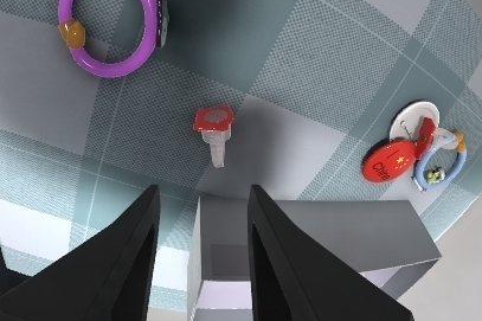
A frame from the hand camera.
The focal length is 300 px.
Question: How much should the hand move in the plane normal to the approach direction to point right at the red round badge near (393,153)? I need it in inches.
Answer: 4.9 inches right and 1.0 inches down

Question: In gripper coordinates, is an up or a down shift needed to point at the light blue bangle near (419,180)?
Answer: down

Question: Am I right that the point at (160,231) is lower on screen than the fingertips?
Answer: yes

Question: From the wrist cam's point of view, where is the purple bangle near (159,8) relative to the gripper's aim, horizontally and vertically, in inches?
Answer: 0.8 inches left and 2.5 inches up

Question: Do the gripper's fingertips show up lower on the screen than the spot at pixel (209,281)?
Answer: no

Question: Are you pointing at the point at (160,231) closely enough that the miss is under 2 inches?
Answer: no

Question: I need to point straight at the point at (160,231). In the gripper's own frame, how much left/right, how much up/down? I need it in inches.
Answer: 1.5 inches left and 4.1 inches down

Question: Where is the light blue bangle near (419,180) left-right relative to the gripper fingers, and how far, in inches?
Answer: 6.7 inches right

